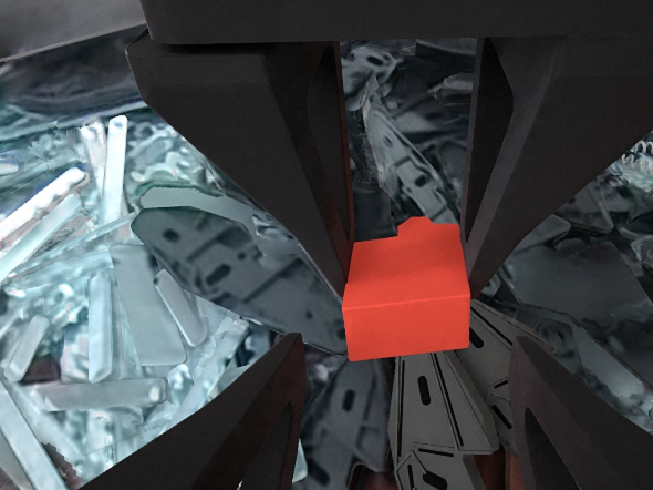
Q1. Please say distance from gripper finger tip until the translucent strip seen at column 53, row 398. Measure in centimetres. Leave out the unit.
A1. 20.6

Q2. Please say distance from gripper finger tip until the dark angular plate seen at column 633, row 320. Measure in centimetres. Leave out the unit.
A2. 14.8

Q3. Please say distance from gripper finger tip until the red block seen at column 394, row 308. Measure in centimetres. Leave out the unit.
A3. 1.1

Q4. Please say distance from gripper finger tip until point column 93, row 22. Measure in centimetres. Leave out the unit.
A4. 41.5

